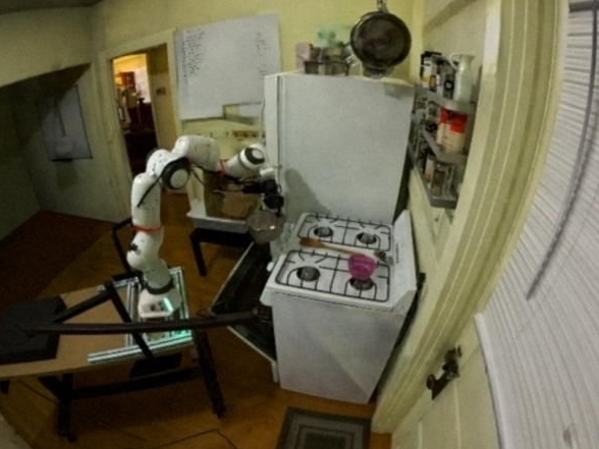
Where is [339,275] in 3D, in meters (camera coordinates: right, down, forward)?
(0.172, 0.218, 1.222)

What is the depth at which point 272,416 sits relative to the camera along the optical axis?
1.447m

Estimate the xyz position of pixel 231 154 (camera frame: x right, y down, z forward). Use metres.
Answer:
(-0.600, -0.620, 2.469)

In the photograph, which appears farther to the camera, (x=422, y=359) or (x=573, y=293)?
(x=422, y=359)

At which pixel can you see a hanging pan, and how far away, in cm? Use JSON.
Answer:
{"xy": [383, 32], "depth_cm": 91.5}

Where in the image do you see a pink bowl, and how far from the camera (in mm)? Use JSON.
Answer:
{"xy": [356, 268], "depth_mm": 1177}

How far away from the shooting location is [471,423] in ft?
1.812

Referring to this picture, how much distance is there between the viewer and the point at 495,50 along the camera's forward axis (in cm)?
40.4

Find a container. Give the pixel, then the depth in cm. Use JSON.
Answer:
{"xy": [453, 147], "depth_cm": 61.5}

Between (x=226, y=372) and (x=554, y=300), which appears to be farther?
(x=226, y=372)

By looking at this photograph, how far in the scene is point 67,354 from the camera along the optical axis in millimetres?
942

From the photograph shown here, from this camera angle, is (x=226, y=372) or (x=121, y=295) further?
(x=226, y=372)

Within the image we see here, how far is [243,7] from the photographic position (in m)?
1.769

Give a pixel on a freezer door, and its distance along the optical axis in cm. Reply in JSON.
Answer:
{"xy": [274, 108], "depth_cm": 139.6}

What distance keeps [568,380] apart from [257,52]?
2.394 m

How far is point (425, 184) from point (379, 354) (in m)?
0.820

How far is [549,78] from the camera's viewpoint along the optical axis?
377mm

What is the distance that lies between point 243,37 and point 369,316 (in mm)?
2095

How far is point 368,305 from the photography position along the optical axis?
1055 millimetres

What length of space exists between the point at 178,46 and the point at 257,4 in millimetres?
770

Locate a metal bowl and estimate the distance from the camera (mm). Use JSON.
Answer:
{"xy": [266, 223], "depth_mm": 1331}

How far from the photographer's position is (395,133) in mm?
1325
